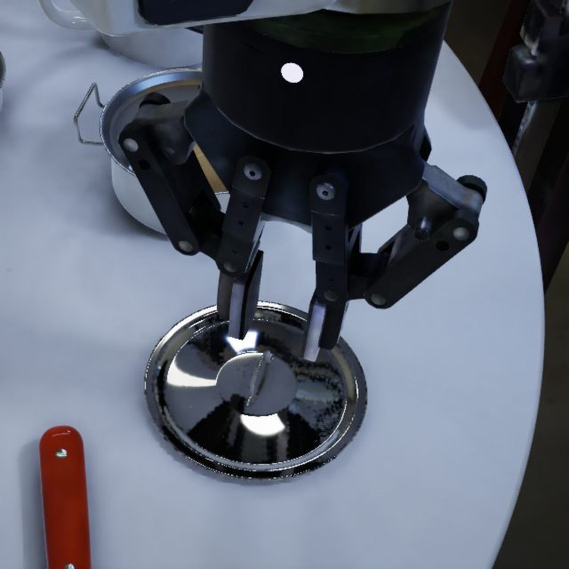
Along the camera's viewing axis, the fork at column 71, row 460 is 39.3 centimeters out.
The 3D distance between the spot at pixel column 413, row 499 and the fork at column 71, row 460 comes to 14.1 centimeters.
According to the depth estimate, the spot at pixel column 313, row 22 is 27.0 centimeters from the camera.
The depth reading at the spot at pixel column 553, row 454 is 133.8 centimeters.
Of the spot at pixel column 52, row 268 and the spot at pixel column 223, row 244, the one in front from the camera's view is the spot at pixel column 223, row 244.
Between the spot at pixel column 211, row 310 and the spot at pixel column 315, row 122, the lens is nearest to the spot at pixel column 315, row 122.
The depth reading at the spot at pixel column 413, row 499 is 41.2 centimeters.
